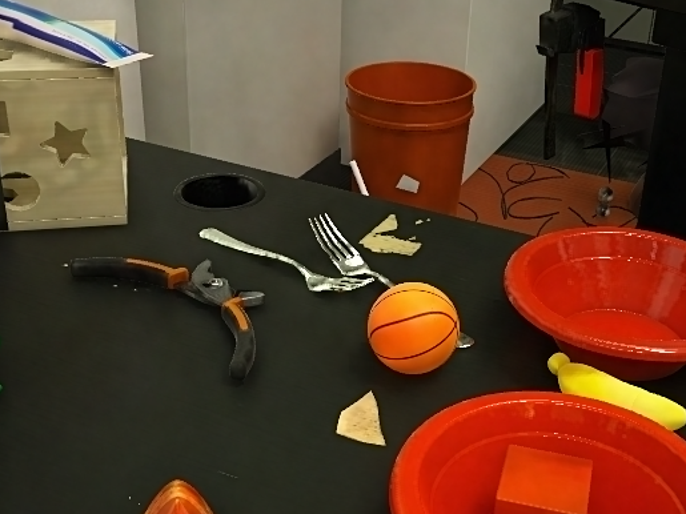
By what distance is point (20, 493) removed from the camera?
22.90 inches

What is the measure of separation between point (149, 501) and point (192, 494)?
6.3 centimetres

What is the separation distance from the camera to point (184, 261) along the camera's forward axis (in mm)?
823

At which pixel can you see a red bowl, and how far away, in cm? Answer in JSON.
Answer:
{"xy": [620, 301], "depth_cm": 76.9}

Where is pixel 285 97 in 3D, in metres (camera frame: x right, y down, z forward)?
(-0.133, -0.371, 2.366)

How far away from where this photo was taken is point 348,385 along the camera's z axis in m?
0.678

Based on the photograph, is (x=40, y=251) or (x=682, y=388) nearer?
(x=682, y=388)

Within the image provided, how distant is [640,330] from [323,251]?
0.865ft

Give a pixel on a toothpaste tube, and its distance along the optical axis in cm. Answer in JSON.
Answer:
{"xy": [59, 37], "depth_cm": 81.2}

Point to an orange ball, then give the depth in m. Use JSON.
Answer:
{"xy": [420, 328], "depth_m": 0.654}

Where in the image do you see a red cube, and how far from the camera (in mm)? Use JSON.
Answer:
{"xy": [534, 494], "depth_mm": 516}

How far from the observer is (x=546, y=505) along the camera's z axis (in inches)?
20.05

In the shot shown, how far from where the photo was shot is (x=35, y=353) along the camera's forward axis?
704mm

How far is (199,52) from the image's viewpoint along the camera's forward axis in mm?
2007

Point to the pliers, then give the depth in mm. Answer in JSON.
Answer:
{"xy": [207, 286], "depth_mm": 766}

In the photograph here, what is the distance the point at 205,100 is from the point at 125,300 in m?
1.352

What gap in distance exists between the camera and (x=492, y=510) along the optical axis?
1.875 feet

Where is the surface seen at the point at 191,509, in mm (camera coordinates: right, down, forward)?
(-78, 129, 523)

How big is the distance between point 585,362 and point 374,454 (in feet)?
0.562

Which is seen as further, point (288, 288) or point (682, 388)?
point (288, 288)

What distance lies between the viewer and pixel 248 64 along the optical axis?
2.183 m

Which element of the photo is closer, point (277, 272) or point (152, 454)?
point (152, 454)
